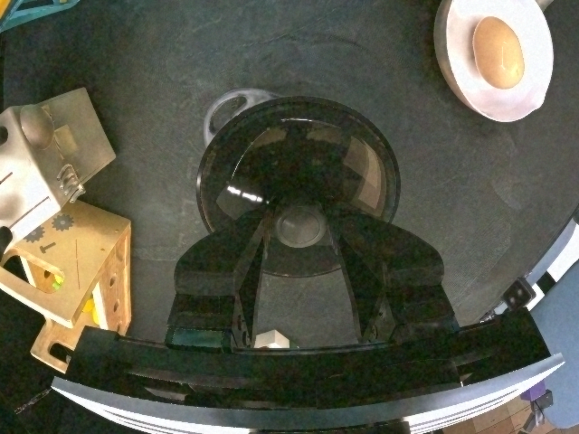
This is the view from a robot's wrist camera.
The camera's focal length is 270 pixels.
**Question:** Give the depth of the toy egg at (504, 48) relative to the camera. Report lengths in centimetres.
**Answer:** 11.8 centimeters

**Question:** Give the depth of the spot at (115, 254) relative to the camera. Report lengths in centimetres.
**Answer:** 22.3 centimeters

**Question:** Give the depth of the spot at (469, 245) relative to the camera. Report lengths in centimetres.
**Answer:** 26.5 centimeters

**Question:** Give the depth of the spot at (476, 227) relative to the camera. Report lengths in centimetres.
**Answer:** 25.1 centimeters

